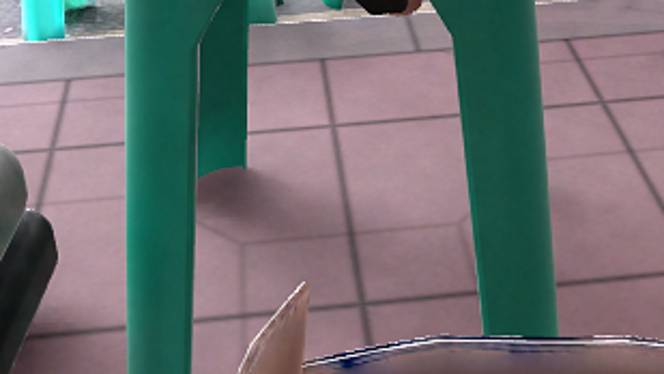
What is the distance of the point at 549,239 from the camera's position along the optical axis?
0.871 meters

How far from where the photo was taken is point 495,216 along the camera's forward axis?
82.6 cm

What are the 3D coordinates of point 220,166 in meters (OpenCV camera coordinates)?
(-0.117, -0.022, 1.215)

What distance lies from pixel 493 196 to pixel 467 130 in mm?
57

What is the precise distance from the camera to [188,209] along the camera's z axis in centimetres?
84.0

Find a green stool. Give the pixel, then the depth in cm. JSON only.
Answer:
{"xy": [205, 121], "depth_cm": 116.5}

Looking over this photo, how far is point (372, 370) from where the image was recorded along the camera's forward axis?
51.9cm

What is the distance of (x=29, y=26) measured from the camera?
1518 millimetres

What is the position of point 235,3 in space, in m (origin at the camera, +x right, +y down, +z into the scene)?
(-0.092, -0.175, 1.088)

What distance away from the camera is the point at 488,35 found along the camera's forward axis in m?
0.764

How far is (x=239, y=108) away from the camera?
117.0 cm

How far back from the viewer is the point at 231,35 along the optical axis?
3.645 ft
